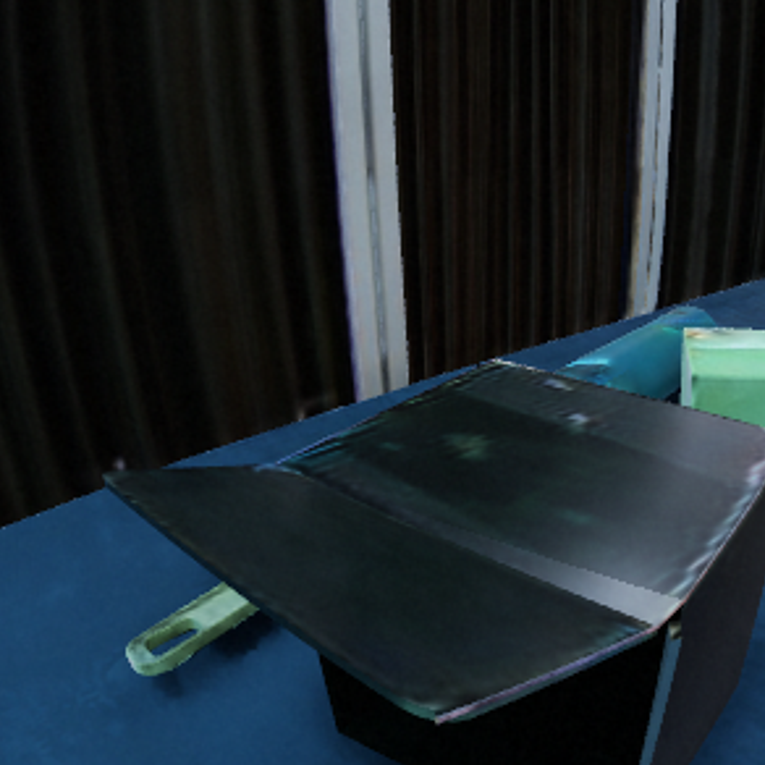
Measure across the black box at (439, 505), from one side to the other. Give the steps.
Real size: about 13.1 cm
Edge pixels: (375, 751), (476, 367)
Apparent size = sqrt((476 - 375)^2 + (751 - 367)^2) = 397 px
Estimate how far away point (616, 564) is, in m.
0.133
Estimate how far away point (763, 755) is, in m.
0.194
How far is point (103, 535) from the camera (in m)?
0.318
